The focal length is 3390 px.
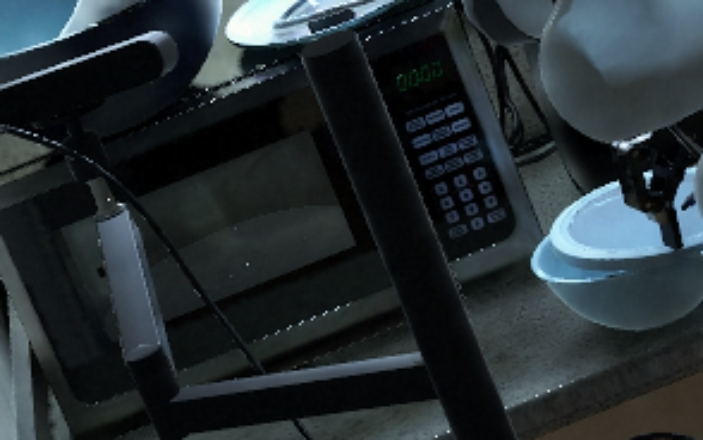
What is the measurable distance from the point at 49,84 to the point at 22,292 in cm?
77.5

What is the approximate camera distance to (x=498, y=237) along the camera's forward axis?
312.5cm

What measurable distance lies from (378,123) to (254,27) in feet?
4.073

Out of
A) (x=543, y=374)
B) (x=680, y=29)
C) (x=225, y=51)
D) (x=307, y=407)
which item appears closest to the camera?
(x=307, y=407)

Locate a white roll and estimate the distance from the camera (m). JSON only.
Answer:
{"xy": [96, 1], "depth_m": 2.945}

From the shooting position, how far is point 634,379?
2.914 metres

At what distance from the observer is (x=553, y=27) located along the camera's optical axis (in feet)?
7.562

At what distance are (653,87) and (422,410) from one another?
75.3cm

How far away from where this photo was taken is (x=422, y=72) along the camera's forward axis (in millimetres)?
3067

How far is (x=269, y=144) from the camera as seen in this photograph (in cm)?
307.2

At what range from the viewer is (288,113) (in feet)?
10.055

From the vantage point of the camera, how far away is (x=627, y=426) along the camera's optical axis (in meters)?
2.962

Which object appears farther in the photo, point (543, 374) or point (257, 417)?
point (543, 374)

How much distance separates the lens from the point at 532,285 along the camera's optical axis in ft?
10.306

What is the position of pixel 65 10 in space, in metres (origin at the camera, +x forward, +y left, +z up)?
(3.216, 0.271, 0.199)

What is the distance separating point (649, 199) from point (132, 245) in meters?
0.622

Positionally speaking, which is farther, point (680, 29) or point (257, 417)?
point (680, 29)

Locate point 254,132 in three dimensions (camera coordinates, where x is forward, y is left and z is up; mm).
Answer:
(3067, 88, 79)
